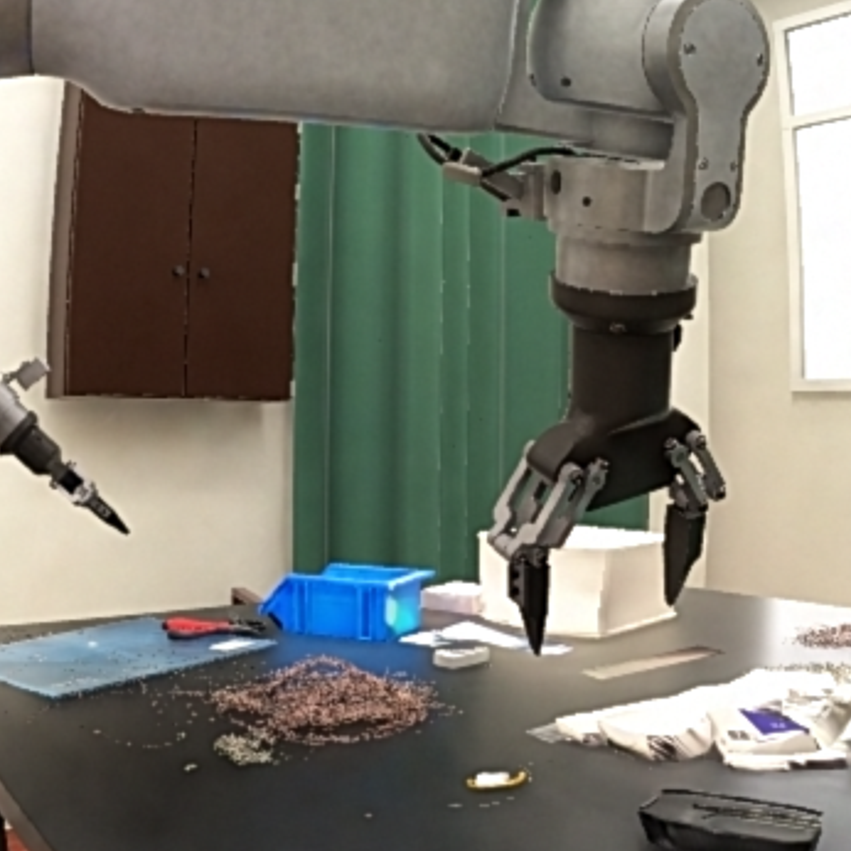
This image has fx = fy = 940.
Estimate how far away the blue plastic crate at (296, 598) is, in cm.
121.2
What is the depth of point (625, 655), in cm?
106.8
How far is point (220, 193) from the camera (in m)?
1.973
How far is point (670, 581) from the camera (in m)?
0.515
